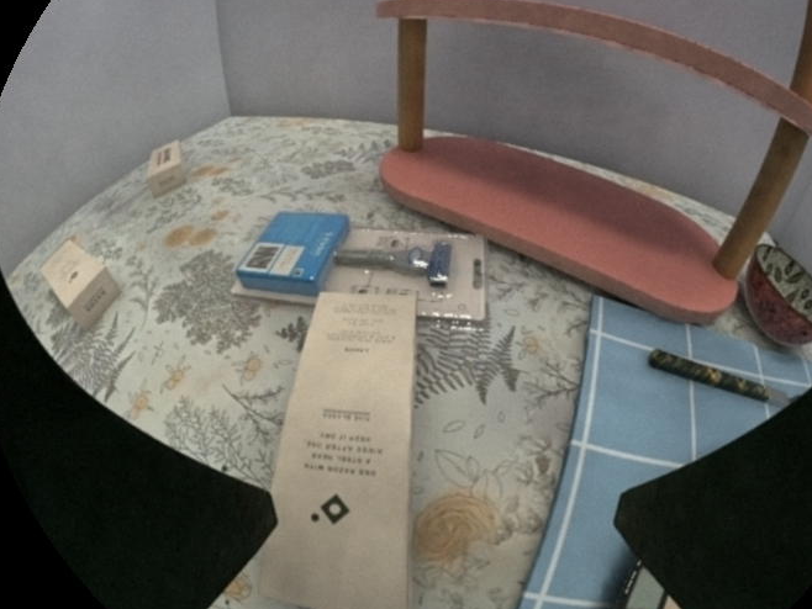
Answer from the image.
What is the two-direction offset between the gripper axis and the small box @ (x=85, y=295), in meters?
0.313 metres to the left, 0.038 metres up
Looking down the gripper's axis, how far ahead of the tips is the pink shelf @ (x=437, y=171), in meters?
Around 0.252 metres
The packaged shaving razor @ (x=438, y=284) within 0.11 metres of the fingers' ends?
No
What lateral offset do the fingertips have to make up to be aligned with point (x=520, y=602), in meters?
0.033 metres to the right
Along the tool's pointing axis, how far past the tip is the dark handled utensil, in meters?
Around 0.109 metres
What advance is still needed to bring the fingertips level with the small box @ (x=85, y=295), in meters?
Around 0.096 metres
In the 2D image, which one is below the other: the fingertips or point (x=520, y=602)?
Point (x=520, y=602)
